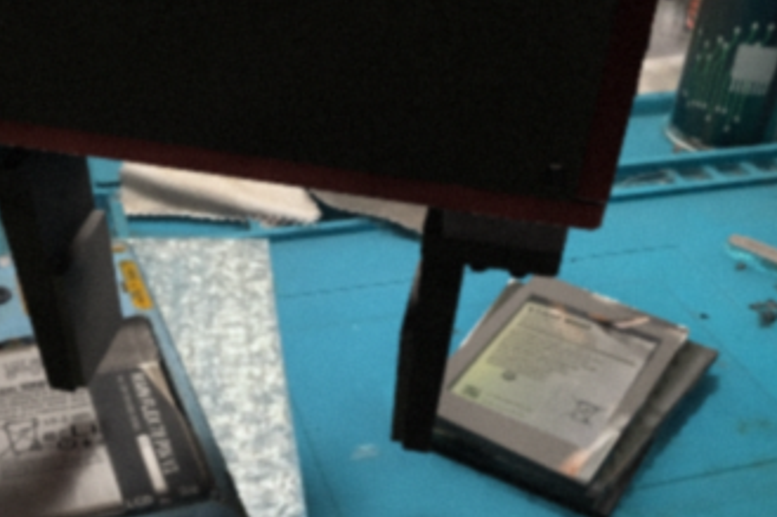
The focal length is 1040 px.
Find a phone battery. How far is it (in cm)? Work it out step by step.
Pixel: (544, 414)
Edges: (472, 334), (639, 414)
Span in the image = √((639 - 472)² + (414 - 334)²) = 185 px
Real span ≈ 5.9 cm
Depth = focal length · real span / span in the image = 1040 · 5.9 / 185 = 33.2 cm
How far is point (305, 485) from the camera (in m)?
0.296
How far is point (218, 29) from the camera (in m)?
0.177
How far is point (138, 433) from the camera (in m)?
0.288
